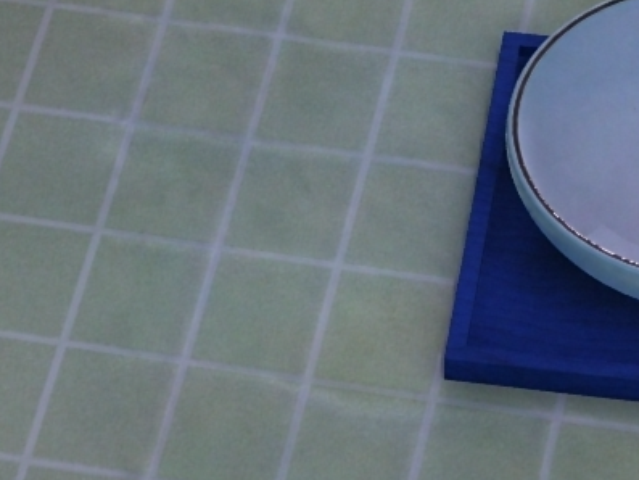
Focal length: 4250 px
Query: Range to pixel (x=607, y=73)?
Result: 1.36 meters.
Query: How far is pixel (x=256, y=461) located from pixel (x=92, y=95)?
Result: 0.16 meters.
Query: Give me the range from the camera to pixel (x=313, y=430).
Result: 1.31 meters.
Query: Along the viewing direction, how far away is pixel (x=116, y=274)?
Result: 1.35 meters.
